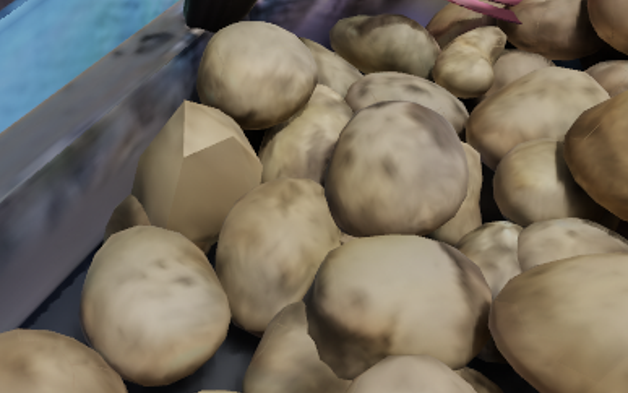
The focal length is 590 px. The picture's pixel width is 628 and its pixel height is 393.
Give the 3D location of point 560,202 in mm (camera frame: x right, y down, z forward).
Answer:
(76, 2, 180)

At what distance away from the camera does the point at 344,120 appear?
221mm

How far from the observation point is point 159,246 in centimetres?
18.1

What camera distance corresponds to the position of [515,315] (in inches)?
5.80

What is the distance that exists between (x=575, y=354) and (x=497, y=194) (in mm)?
71

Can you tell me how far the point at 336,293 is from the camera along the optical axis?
163mm

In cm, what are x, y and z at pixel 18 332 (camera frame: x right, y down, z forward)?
(-7.5, 3.4, 15.9)

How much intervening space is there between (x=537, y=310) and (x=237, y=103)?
0.381ft

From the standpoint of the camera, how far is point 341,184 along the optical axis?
187 millimetres

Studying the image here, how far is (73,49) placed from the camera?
26.5 cm

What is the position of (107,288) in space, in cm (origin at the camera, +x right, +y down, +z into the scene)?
(-5.5, 2.4, 16.6)

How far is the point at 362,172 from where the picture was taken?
181 millimetres

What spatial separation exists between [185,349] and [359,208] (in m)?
0.064

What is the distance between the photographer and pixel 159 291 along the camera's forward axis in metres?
0.165

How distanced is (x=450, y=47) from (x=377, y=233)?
3.83 inches

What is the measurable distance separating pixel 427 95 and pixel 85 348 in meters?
0.144

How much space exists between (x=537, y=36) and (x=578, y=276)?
134mm

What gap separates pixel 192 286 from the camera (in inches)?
6.73
